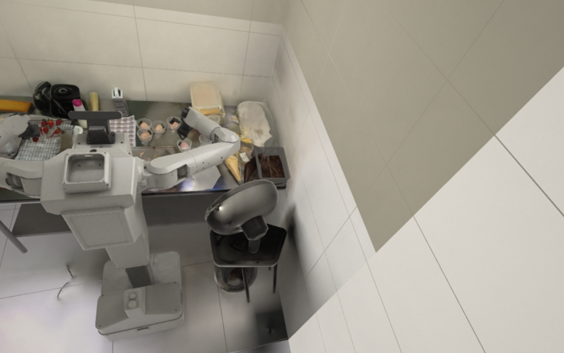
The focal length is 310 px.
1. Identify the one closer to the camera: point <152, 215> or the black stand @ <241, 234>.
the black stand @ <241, 234>
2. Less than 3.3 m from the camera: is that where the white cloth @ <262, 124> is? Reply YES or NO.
YES
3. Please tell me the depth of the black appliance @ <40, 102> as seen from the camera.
~2.10 m
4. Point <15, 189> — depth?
~1.23 m
